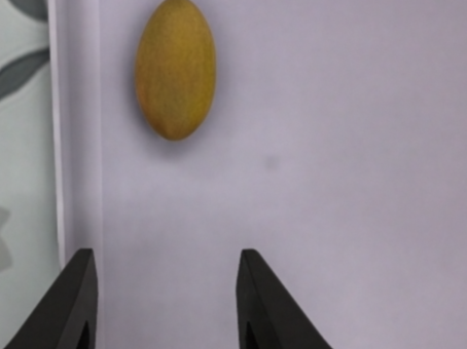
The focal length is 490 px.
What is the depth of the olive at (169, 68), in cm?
13.5
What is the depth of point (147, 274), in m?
0.165
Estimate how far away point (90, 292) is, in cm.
10.1
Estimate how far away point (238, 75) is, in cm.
14.8
